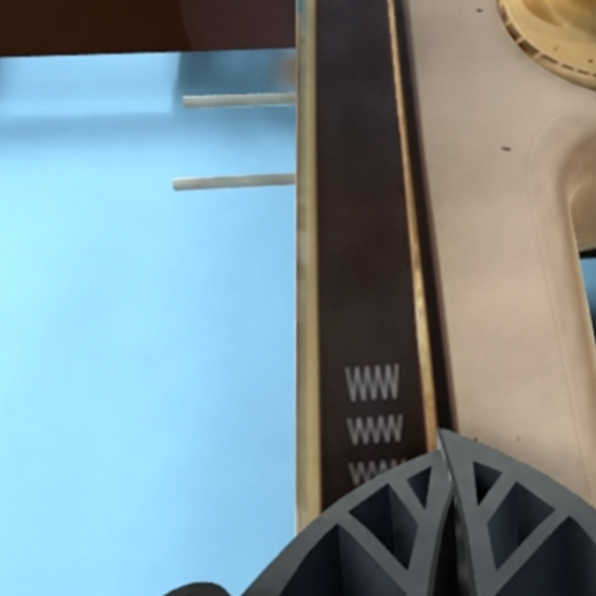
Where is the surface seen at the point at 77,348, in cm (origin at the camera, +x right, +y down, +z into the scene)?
(-21.1, 4.9, 70.2)

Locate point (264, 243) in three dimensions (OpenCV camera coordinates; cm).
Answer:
(-2.7, -6.5, 73.2)

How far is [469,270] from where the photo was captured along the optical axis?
0.479 feet

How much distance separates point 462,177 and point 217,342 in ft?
1.773

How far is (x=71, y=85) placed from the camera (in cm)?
89.5

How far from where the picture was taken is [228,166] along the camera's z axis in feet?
2.608

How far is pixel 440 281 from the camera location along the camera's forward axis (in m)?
0.145

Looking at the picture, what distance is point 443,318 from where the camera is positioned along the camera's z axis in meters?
0.140

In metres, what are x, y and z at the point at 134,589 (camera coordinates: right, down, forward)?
(-0.127, 0.248, 0.580)

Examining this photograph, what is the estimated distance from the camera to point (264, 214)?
75.2 centimetres

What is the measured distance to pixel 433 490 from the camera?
90 millimetres

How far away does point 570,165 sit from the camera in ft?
0.541

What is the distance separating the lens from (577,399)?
0.131 m

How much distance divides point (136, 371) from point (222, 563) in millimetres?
211
